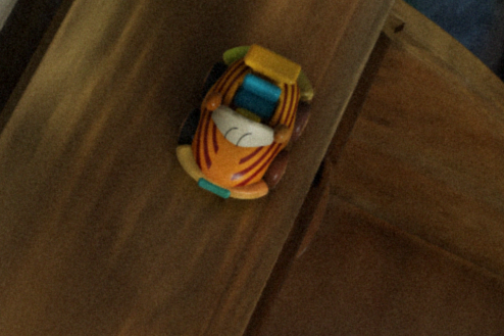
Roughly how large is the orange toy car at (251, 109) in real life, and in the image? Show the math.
Real span: about 11.5 cm
Opposite edges: (211, 191), (279, 55)
Span in pixels = sqrt((279 - 211)^2 + (191 - 55)^2) = 152 px
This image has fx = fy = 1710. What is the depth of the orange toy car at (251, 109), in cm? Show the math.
Depth = focal length * real span / span in pixels = 1710 * 11.5 / 152 = 129.4 cm
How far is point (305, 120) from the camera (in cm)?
131.2
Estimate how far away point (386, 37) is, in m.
1.453
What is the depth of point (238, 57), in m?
1.323
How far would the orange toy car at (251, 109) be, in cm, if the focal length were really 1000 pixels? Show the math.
Depth = focal length * real span / span in pixels = 1000 * 11.5 / 152 = 75.7 cm
